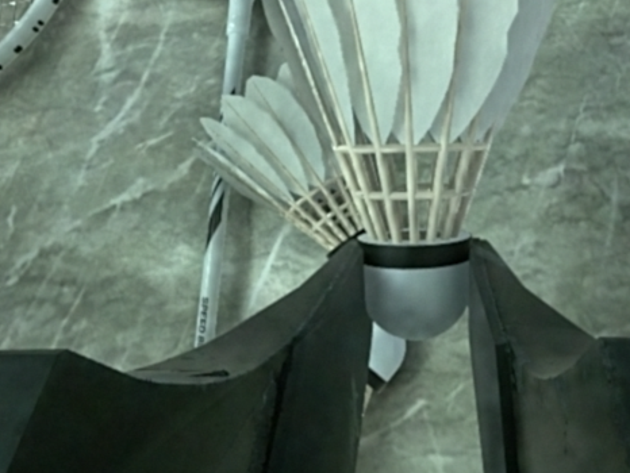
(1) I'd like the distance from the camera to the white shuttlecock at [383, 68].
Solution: Around 11.4 centimetres.
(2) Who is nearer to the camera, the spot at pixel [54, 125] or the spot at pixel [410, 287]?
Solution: The spot at pixel [410, 287].
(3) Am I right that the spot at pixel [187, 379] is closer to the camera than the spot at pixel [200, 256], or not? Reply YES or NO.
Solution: YES.
